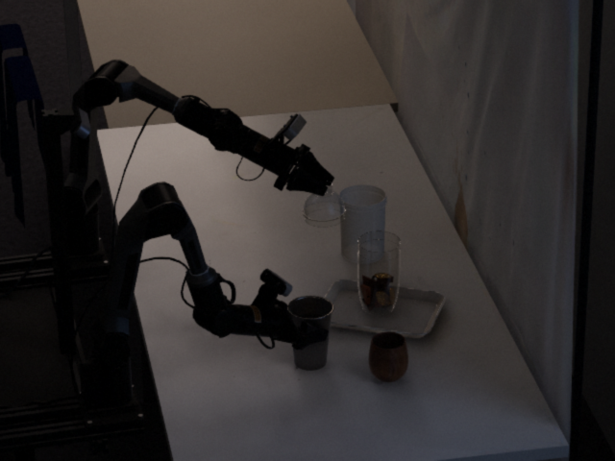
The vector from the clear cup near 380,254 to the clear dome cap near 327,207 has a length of 0.14 m.
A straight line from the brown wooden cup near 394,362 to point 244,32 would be 1.76 m long.
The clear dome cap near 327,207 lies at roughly 4.30 m from the camera.
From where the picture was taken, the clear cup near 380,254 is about 4.28 m away.
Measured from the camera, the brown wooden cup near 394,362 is 4.11 m away.
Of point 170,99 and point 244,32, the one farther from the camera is point 244,32.
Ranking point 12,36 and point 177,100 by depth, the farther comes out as point 12,36.
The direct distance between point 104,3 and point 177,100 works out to 1.59 m.
